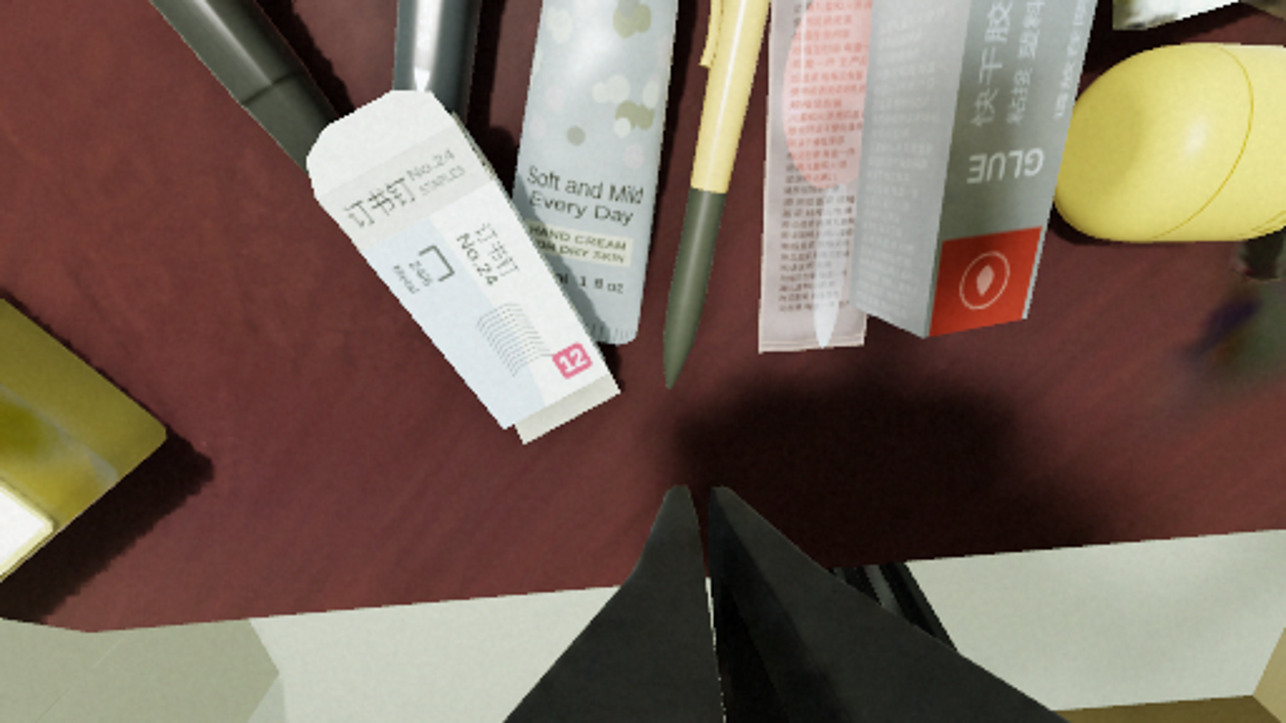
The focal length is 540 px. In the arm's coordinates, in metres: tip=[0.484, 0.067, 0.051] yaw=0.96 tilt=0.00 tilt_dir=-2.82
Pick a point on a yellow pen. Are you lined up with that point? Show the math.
Yellow pen: at (744, 36)
Spot straight below the gripper: (677, 366)
Gap right in the picture: about 0.013 m
Gap up in the picture: about 0.081 m
Picture right, in the arm's axes = (cos(yaw), sin(yaw)) = (cos(0.96), sin(0.96)) = (0.574, 0.819)
Picture up, in the arm's axes = (-sin(yaw), cos(yaw)) = (-0.819, 0.574)
Move = gap right * picture right + gap up * picture up = 0.013 * (0.574, 0.819) + 0.081 * (-0.819, 0.574) = (-0.059, 0.057) m
New position = tip + move = (0.484, 0.067) + (-0.059, 0.057) = (0.425, 0.124) m
Distance to move = sqrt((-0.059)^2 + 0.057^2) = 0.082 m
Lined up (within 0.02 m)? 0.082 >= 0.02, so no
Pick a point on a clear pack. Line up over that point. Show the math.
Clear pack: at (792, 277)
Spot straight below the gripper: (677, 366)
Gap right in the picture: about 0.029 m
Gap up in the picture: about 0.026 m
Picture right, in the arm's axes = (cos(yaw), sin(yaw)) = (cos(0.96), sin(0.96)) = (0.574, 0.819)
Picture up, in the arm's axes = (-sin(yaw), cos(yaw)) = (-0.819, 0.574)
Move = gap right * picture right + gap up * picture up = 0.029 * (0.574, 0.819) + 0.026 * (-0.819, 0.574) = (-0.005, 0.039) m
New position = tip + move = (0.484, 0.067) + (-0.005, 0.039) = (0.479, 0.106) m
Distance to move = sqrt((-0.005)^2 + 0.039^2) = 0.039 m
Lined up before moving (within 0.02 m)? 0.039 >= 0.02, so no
